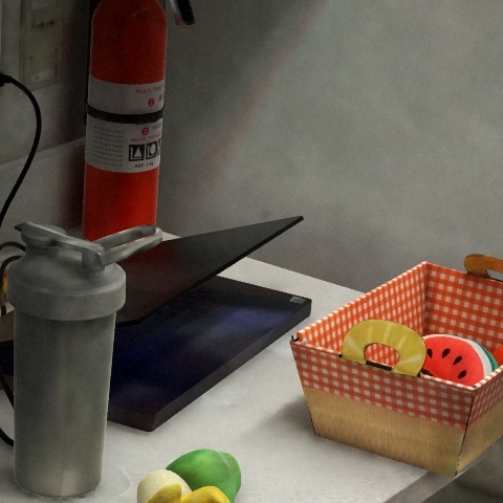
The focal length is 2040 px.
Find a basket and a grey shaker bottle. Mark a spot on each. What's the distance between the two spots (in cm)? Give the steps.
Basket: at (343, 397), depth ≈ 183.6 cm
Grey shaker bottle: at (75, 381), depth ≈ 168.5 cm
Gap in the image plane ≈ 23.3 cm
Depth gap = 183.6 − 168.5 = 15.1 cm
Total distance = √(gap in the image plane² + depth gap²) = √(23.3² + 15.1²) = 27.8 cm
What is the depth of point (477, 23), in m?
2.145
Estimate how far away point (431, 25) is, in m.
2.177
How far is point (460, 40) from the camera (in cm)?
216.1
